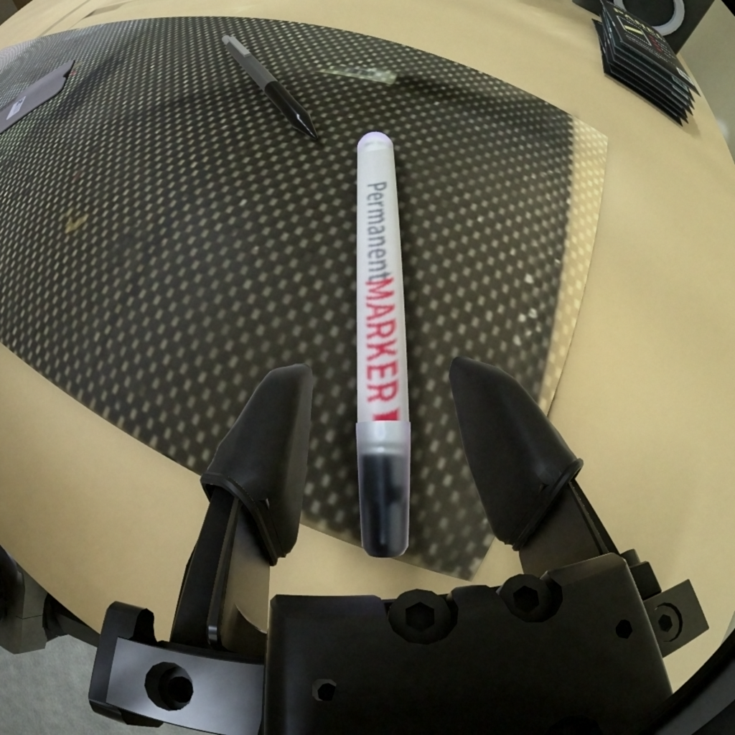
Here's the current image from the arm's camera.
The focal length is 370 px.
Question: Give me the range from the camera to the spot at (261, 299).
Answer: It's roughly 125 mm from the lens.

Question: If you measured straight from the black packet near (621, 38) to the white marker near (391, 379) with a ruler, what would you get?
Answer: Approximately 346 mm.

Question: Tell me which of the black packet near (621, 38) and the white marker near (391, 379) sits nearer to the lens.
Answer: Should be the white marker.

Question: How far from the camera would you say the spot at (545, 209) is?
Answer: I'd say 143 mm.

